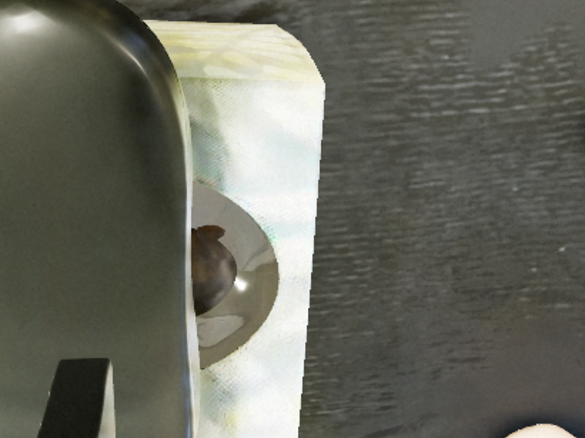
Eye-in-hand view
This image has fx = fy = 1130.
**Give me the range from the camera to the spot at column 67, row 307.**
28.1 centimetres.

**How much more remote from the camera is the spot at column 501, row 27 than the spot at column 294, row 127?**
13.0 centimetres.

**Give me the range from the camera to the spot at column 512, row 131.**
46.1 centimetres.

**What is the distance between the camera and the spot at column 159, row 345?**
28.6 centimetres.

**Tell me the distance from the camera to the spot at column 561, row 60.**
45.3 centimetres.

